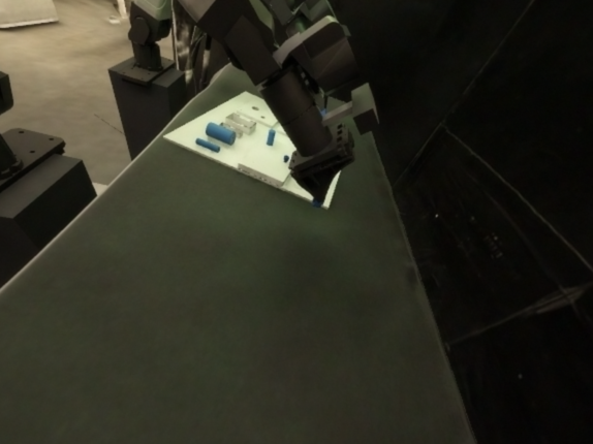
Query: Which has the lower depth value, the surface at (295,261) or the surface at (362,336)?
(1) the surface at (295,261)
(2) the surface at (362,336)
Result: (2) the surface at (362,336)
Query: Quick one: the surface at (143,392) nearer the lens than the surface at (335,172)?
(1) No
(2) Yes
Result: (2) Yes
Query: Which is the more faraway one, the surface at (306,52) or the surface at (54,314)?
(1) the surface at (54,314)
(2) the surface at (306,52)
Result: (1) the surface at (54,314)
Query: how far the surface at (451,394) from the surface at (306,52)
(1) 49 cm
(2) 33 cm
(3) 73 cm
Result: (1) 49 cm
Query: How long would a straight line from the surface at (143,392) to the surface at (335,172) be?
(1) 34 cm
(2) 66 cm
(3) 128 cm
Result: (1) 34 cm
